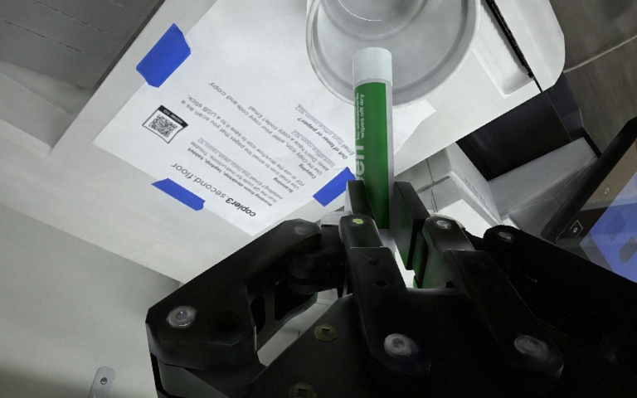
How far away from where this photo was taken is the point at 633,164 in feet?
1.45

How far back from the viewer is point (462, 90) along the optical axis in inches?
13.91

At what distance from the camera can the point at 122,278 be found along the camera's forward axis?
0.74 meters

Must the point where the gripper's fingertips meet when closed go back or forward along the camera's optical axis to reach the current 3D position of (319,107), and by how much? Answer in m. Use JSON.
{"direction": "forward", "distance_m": 0.193}

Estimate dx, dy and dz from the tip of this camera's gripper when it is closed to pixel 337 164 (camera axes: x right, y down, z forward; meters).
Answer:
(-0.005, -0.039, 0.247)

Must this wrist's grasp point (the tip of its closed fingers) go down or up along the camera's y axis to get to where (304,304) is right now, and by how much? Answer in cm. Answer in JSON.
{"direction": "down", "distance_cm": 3.2}

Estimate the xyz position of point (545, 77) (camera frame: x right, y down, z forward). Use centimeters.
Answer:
(20.2, -10.8, 34.7)

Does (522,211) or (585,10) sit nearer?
(522,211)

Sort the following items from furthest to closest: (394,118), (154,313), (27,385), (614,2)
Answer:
1. (614,2)
2. (27,385)
3. (394,118)
4. (154,313)

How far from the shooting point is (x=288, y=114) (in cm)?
37.1

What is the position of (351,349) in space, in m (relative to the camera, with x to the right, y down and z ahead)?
(0.007, 0.031, 0.081)

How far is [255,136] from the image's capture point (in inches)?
15.42

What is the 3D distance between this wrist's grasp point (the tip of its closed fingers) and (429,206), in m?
0.25

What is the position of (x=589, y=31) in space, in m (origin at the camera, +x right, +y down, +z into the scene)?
(0.920, -0.568, 1.323)

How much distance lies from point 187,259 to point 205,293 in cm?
50.1

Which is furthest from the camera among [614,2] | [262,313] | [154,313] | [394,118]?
[614,2]

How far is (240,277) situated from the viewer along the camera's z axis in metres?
0.10

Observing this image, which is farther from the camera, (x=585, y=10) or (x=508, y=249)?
(x=585, y=10)

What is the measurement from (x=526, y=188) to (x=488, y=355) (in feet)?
1.56

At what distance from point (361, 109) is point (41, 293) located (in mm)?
678

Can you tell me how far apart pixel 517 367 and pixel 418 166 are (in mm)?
389

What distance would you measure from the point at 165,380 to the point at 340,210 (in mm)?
423

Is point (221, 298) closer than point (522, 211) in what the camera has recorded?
Yes

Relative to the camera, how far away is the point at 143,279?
2.524ft

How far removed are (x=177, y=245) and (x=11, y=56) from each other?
0.28 metres

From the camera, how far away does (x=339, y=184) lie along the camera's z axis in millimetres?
443

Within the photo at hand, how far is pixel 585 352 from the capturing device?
0.08m
